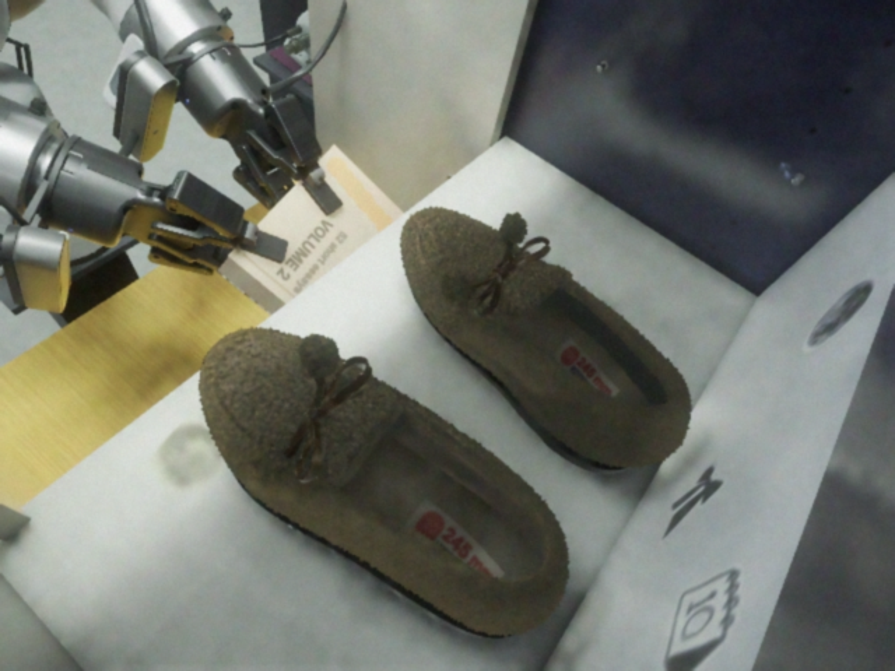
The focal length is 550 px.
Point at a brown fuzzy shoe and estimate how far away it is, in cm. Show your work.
Position in the image: (413, 505)
Edges: (207, 353), (555, 612)
Apparent size = sqrt((555 - 207)^2 + (612 - 353)^2) = 434 px
Actual size ≈ 24.1 cm
Depth = focal length * actual size / apparent size = 550 * 24.1 / 434 = 30.5 cm
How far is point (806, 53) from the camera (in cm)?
36.2
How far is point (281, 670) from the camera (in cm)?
29.6
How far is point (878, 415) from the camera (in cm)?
17.1
